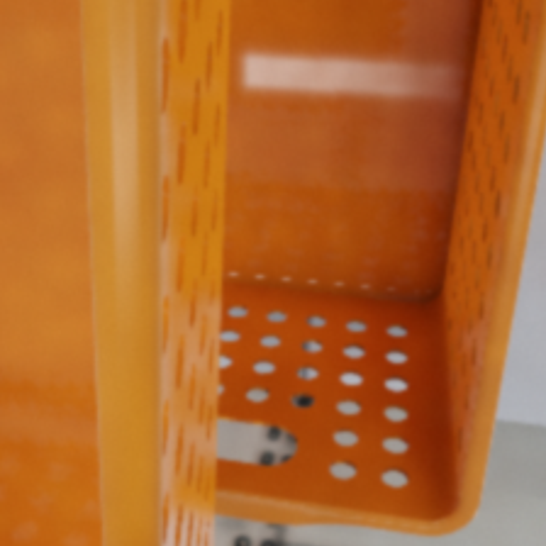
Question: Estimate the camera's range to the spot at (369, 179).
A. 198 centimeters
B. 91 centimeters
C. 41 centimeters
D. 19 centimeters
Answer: C. 41 centimeters

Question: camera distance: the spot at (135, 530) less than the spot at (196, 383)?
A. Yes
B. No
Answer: A. Yes

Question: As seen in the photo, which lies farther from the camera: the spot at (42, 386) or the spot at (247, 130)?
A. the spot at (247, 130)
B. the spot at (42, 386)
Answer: A. the spot at (247, 130)

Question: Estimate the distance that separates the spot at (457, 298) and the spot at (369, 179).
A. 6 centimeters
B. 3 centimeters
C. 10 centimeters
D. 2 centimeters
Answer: A. 6 centimeters

